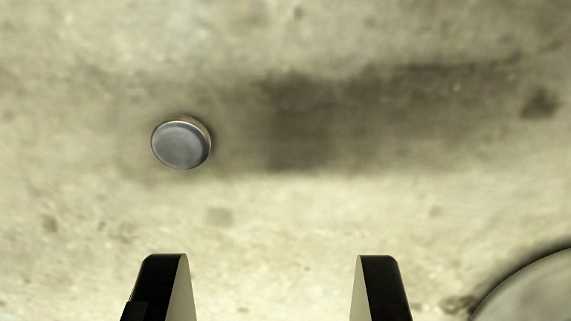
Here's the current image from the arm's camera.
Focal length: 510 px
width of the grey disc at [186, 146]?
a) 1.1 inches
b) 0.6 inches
b) 0.6 inches
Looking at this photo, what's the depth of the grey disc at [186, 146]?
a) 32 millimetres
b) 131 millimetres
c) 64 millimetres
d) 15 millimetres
b) 131 millimetres
